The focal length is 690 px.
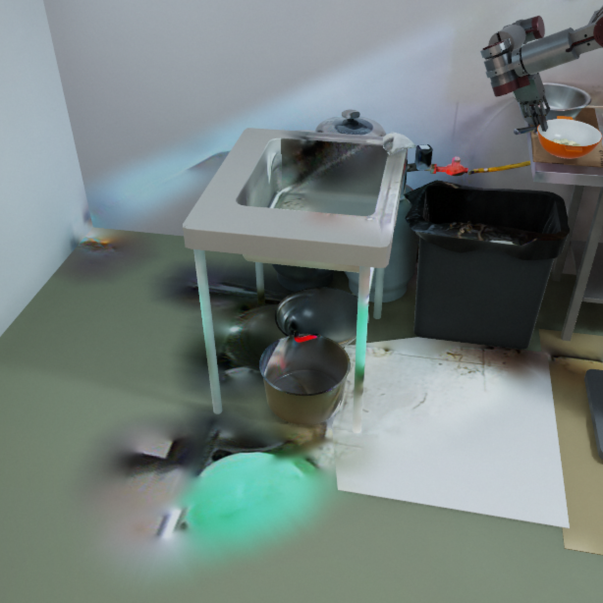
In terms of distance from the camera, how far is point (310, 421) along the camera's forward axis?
7.967ft

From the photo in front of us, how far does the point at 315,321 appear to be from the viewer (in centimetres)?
289.1

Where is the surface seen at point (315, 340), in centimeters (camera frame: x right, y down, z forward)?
(5.3, 14.4, 257.7)

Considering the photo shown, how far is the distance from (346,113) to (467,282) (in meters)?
0.790

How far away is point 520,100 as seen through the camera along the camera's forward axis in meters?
2.241

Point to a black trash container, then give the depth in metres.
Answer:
(543,223), 2.663 metres

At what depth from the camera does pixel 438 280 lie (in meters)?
2.618

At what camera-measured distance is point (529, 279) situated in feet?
8.319

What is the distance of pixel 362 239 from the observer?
6.401 ft

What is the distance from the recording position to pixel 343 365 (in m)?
2.523

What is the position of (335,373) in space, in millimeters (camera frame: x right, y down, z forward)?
(127, 270, 2597)

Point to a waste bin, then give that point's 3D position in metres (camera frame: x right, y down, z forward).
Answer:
(446, 307), at (0.562, 0.024, 2.693)

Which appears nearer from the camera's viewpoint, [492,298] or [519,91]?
[519,91]

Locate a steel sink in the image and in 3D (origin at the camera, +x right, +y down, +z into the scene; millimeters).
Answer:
(292, 205), at (-35, -355, 2550)

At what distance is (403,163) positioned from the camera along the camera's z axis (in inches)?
91.40

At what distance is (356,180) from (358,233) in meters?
0.614

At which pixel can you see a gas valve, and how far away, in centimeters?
(425, 156), 266.5 centimeters

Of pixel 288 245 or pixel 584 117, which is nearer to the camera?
pixel 288 245

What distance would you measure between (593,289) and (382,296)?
2.675 ft

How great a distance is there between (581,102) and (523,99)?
1.434 ft

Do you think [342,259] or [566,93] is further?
[566,93]

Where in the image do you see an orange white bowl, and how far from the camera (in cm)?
(580, 135), 231.5 cm
